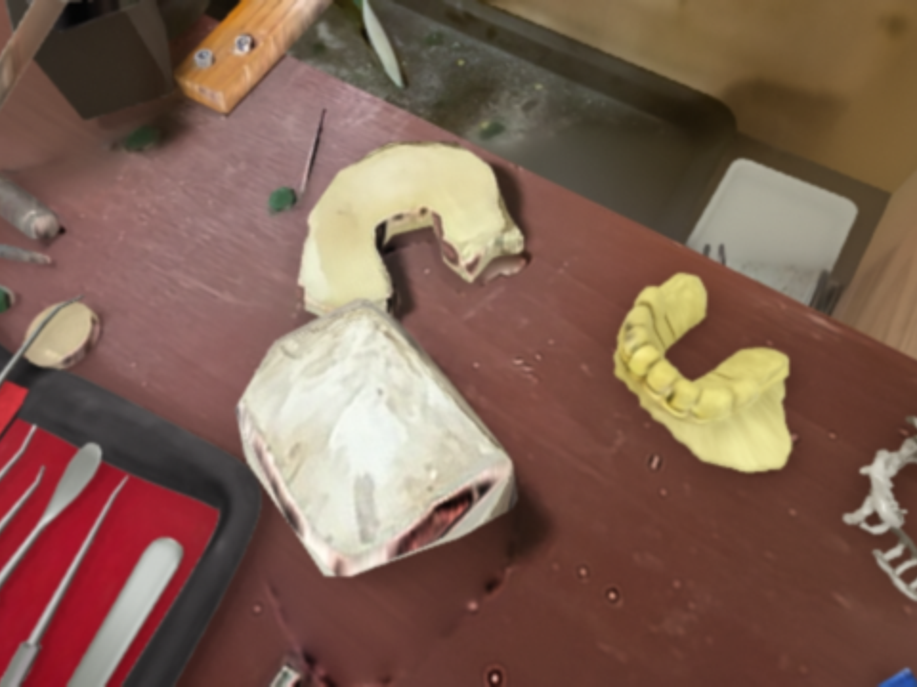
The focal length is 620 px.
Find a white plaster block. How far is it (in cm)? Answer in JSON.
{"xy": [371, 468], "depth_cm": 13.6}
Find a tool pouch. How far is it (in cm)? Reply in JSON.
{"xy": [178, 491], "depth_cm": 16.8}
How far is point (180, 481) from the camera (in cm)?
16.7
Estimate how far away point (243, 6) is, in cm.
24.3
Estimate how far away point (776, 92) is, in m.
0.391
